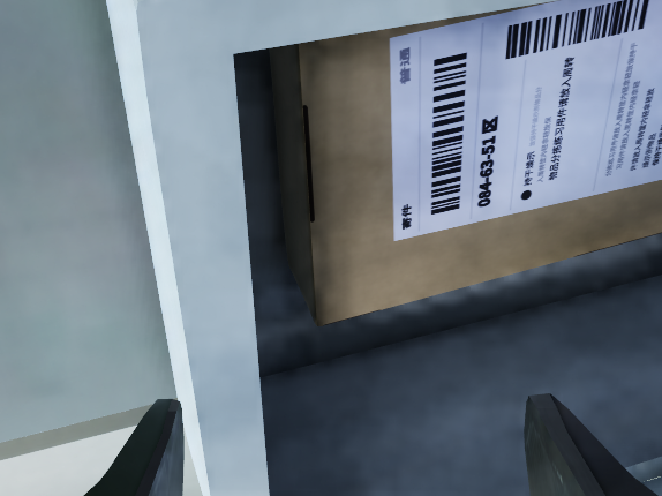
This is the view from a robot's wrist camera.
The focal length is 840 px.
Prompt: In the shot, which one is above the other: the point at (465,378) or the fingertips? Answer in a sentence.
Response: In the shot, the point at (465,378) is above the fingertips.

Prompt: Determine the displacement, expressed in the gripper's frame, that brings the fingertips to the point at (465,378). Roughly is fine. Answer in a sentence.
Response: It's 5 centimetres to the right, 7 centimetres down and 16 centimetres forward in the gripper's frame.

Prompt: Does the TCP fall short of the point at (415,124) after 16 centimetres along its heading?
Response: no

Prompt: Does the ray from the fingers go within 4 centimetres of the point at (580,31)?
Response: no

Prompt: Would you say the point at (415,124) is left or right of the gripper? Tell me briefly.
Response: Going by the photo, right.

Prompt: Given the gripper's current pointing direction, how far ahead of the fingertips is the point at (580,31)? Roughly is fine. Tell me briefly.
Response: Looks like 10 centimetres.

